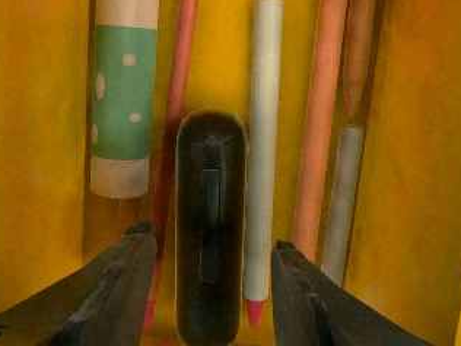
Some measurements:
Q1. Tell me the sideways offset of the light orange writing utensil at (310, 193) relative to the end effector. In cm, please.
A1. right 3.3 centimeters

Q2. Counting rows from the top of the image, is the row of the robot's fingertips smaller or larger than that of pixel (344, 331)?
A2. smaller

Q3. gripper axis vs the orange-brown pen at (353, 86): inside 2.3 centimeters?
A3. no

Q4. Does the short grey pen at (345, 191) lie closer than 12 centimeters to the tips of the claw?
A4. yes

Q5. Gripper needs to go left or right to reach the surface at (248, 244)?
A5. right

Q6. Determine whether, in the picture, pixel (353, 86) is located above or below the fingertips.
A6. above

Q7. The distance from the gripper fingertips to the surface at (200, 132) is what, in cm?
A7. approx. 3.1 centimeters

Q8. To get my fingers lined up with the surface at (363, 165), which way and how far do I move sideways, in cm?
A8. right 5.3 centimeters

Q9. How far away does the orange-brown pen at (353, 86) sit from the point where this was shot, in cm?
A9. approx. 16.5 centimeters

